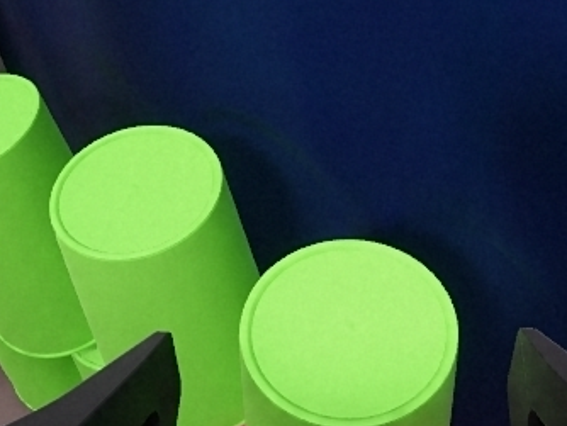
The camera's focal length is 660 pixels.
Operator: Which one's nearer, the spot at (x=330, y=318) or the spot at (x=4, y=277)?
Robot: spot at (x=330, y=318)
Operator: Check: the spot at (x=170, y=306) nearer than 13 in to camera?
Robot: yes
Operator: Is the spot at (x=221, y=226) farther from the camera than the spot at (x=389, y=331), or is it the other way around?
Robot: spot at (x=221, y=226)
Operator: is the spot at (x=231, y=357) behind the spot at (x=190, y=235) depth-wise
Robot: yes
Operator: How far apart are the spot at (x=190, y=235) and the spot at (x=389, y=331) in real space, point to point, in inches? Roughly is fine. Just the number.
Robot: 2
